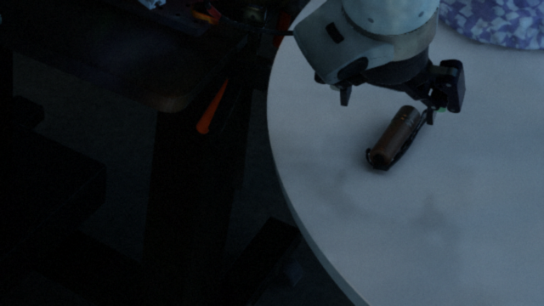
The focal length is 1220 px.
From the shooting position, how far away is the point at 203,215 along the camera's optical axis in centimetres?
182.5

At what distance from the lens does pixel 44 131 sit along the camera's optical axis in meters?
2.489

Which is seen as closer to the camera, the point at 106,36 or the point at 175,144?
the point at 106,36

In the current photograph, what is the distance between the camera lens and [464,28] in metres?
1.535

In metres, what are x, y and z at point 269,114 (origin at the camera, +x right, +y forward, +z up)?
(-0.002, 1.386, 0.044)

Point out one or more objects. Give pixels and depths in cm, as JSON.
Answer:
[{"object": "flashlight", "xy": [394, 141], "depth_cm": 132.8}]

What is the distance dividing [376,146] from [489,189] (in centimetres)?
12.9

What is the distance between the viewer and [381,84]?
1221 millimetres

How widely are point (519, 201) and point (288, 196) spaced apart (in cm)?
24.9

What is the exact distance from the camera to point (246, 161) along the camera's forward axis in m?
2.469

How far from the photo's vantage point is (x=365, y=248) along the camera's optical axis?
122.9 cm

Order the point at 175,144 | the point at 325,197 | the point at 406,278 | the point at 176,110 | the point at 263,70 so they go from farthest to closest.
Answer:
1. the point at 175,144
2. the point at 263,70
3. the point at 176,110
4. the point at 325,197
5. the point at 406,278

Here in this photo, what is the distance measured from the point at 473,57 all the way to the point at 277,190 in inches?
37.51

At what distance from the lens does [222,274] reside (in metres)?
2.216

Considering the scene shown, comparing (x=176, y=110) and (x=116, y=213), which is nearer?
(x=176, y=110)

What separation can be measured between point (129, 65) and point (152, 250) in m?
0.544

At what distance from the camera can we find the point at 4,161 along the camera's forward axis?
211.7cm

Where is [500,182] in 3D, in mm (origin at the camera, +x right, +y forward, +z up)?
(248, 1326, -32)
